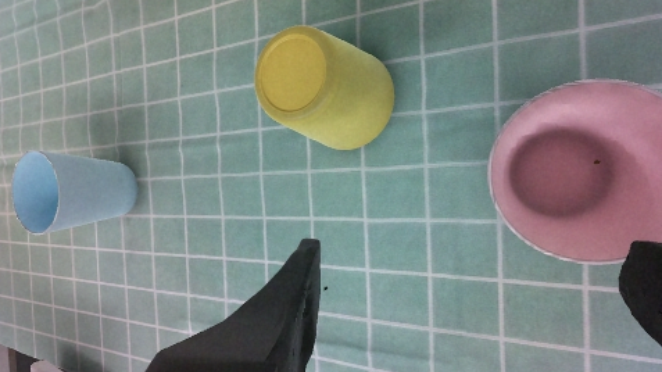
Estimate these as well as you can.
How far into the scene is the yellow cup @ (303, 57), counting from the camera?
20.1 cm.
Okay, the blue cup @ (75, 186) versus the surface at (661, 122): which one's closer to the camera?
The surface at (661, 122).
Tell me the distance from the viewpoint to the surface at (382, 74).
24.8 cm.
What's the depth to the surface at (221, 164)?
33.3 cm.
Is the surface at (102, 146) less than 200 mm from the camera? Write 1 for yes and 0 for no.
0
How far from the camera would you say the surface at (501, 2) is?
23.3 cm.
